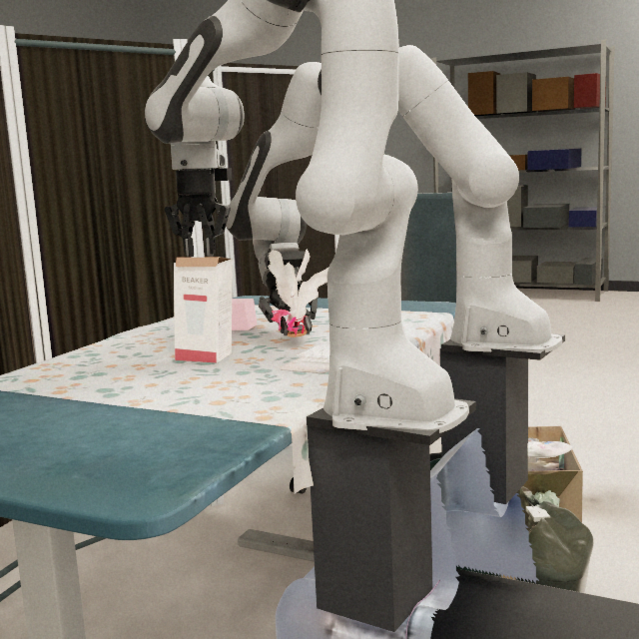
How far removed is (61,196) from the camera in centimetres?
215.5

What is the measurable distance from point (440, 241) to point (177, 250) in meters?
0.887

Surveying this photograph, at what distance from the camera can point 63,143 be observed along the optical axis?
214.3 cm

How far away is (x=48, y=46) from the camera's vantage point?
208.0cm

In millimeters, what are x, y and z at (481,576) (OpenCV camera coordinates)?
(368, 584, 1807)

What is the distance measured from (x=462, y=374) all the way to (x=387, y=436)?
1.729 feet

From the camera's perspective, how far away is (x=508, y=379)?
1581 mm

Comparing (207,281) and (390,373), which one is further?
(207,281)

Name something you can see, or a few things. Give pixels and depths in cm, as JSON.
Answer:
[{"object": "white cardboard box", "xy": [198, 331], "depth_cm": 159.6}, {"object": "white bag", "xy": [534, 452], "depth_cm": 211.2}, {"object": "white pink feathery ornament", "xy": [296, 305], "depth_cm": 170.0}]

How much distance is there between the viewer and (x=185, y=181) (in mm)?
1539

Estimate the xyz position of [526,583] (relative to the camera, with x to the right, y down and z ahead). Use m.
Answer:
(0.460, 0.587, 1.769)

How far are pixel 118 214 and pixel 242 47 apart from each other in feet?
3.578

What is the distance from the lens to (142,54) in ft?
7.456

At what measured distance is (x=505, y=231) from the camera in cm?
157.7

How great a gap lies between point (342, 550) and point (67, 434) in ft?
1.501

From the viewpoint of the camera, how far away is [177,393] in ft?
4.574

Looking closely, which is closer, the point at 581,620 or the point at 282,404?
the point at 282,404

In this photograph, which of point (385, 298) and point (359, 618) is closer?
point (385, 298)
